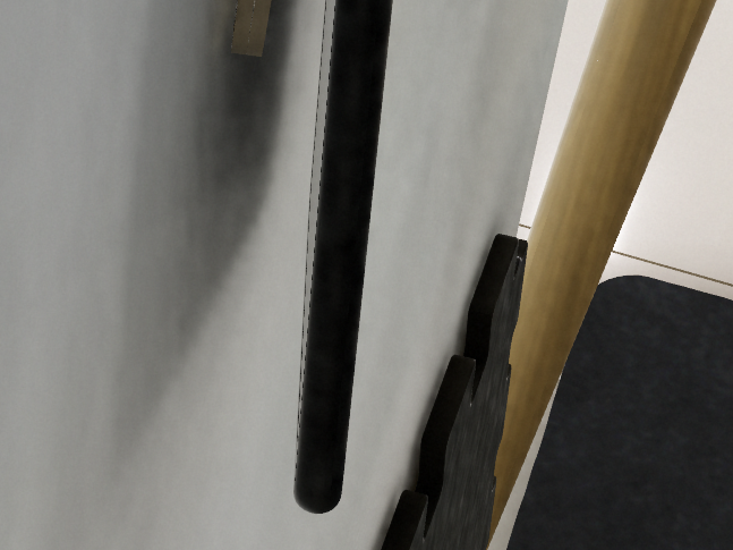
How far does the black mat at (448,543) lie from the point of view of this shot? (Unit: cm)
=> 74.7
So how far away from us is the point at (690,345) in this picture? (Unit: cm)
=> 160.9
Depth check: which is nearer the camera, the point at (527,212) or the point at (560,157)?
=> point at (560,157)
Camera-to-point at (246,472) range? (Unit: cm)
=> 38.6
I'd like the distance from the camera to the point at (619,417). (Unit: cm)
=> 155.1
